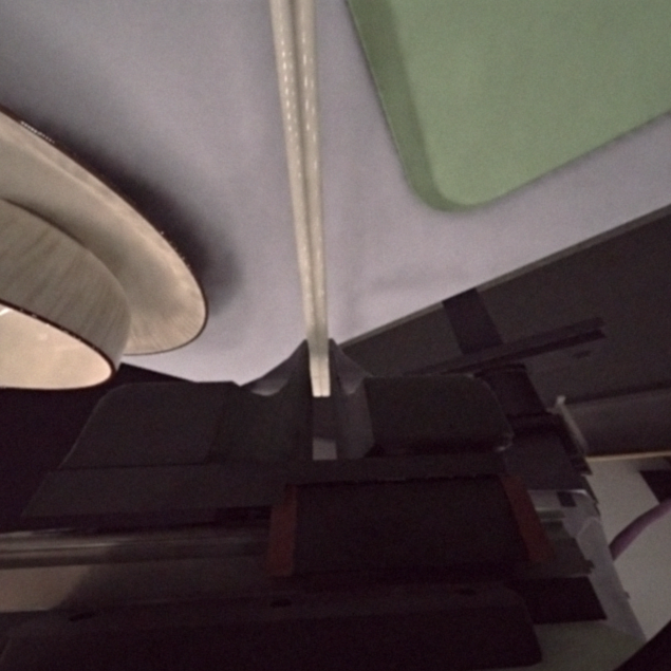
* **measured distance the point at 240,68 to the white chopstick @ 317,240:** 67 millimeters
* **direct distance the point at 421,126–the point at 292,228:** 77 millimeters
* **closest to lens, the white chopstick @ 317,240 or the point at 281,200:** The white chopstick @ 317,240
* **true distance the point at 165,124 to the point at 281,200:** 52 millimeters
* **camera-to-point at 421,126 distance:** 89 millimeters
